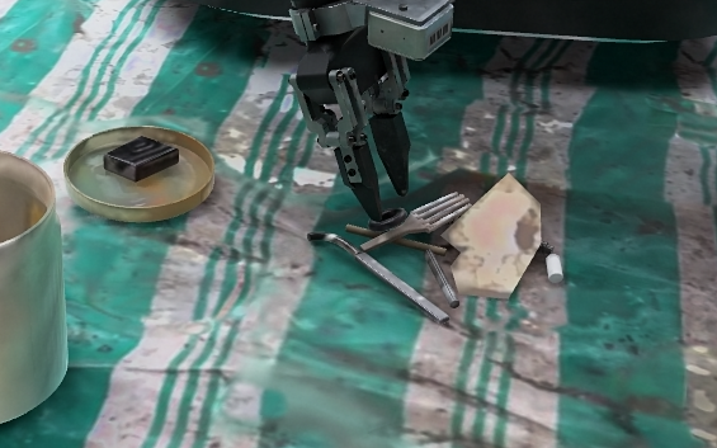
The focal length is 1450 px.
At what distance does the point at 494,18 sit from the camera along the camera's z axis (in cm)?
117.0

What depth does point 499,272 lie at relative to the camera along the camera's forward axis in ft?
3.25

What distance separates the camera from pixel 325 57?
3.053 feet

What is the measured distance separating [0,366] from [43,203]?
99mm

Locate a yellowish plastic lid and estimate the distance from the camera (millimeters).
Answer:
(86, 163), 1070 millimeters

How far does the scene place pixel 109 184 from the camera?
1.05 metres

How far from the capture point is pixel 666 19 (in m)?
1.17

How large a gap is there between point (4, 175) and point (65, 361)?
0.387ft

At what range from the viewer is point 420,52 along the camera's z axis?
0.91 meters

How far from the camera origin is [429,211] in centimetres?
102.7

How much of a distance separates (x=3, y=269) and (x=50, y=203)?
0.176 feet

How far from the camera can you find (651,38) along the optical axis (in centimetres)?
118.1

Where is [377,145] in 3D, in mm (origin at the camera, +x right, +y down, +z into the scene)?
(13, -55, 1015)

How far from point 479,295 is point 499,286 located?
16mm

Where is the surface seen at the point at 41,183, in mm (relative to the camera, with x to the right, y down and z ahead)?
(-184, -23, 833)

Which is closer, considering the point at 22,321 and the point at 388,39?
the point at 22,321
